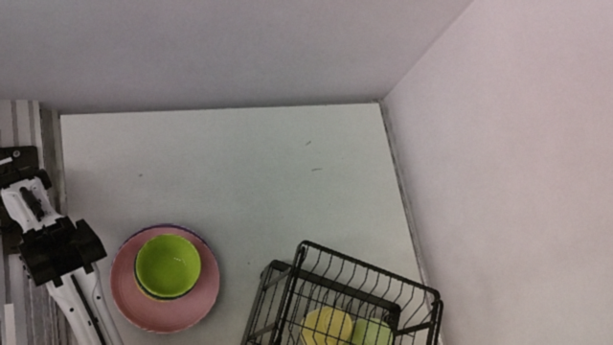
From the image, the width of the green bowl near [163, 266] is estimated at 112 millimetres.
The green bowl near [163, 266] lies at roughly 1192 millimetres from the camera.
